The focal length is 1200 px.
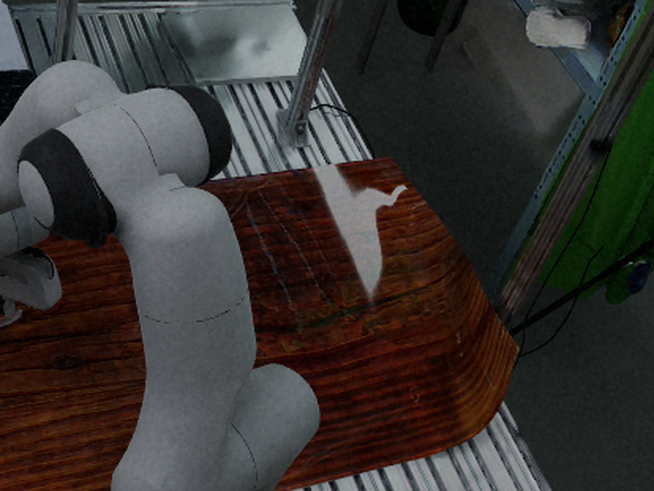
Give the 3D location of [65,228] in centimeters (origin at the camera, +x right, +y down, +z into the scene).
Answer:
(-24.3, -1.6, 110.8)

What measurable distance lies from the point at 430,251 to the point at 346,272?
16.2 cm

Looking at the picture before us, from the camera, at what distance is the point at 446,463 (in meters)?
1.785

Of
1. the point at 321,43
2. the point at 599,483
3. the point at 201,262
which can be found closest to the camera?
the point at 201,262

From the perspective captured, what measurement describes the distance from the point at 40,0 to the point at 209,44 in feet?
4.500

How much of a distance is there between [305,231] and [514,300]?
0.385m

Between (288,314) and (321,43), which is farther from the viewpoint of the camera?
(321,43)

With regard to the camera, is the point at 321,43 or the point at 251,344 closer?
the point at 251,344

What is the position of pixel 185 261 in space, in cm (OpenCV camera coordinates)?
(-13.0, 1.4, 109.7)

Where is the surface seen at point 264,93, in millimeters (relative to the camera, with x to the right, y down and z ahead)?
(-117, -285, 2256)

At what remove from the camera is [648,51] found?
59.69 inches

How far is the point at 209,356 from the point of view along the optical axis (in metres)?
1.141

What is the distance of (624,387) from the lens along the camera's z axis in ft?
9.904

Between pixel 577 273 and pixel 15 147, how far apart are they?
1790 millimetres

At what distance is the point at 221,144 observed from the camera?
1.176m

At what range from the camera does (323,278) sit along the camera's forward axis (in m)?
1.971

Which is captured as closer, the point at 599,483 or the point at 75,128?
the point at 75,128

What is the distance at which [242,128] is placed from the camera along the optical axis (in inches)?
85.59

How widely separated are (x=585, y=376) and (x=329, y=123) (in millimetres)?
1128

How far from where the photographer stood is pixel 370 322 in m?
1.932

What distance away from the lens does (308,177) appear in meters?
2.127

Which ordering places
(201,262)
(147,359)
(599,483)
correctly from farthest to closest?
1. (599,483)
2. (147,359)
3. (201,262)

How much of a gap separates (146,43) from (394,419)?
907 mm
